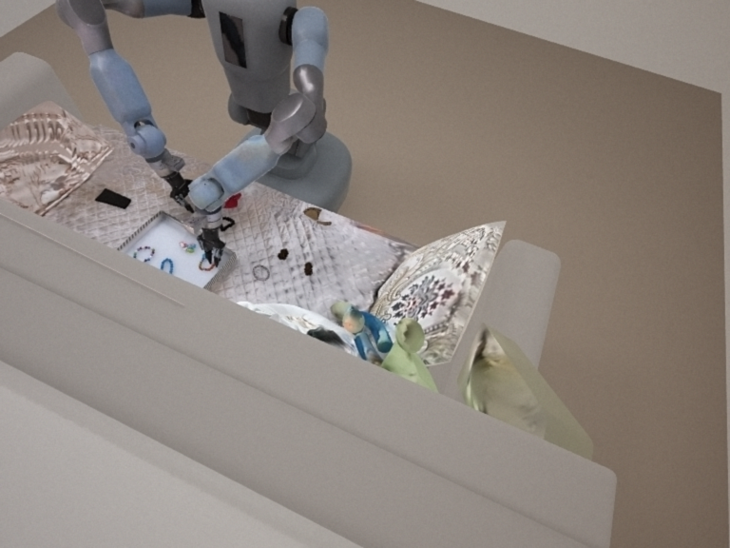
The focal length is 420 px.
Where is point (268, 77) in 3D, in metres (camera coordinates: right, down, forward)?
(-0.313, -0.636, 1.353)

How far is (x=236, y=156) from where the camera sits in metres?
1.122

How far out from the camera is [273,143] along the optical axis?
43.37 inches

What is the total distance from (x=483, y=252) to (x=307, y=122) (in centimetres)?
57.1

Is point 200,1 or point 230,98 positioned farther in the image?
point 230,98

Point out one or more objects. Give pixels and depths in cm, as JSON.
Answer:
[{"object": "green blue toy", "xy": [407, 342], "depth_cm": 86.7}]

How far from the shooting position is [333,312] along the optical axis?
1.332m

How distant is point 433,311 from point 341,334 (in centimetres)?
25.6

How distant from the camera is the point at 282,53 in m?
1.314

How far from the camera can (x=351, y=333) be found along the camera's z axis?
3.829 ft

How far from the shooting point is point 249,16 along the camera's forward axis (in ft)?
3.915

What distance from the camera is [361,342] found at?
1.103m

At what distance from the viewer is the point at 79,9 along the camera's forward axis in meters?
1.064

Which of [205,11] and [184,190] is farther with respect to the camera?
[184,190]

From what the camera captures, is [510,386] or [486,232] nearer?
[510,386]

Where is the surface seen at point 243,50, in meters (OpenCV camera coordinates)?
(-0.369, -0.678, 1.270)

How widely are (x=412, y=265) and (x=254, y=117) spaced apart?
828mm

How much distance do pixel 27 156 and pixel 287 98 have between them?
3.622 feet
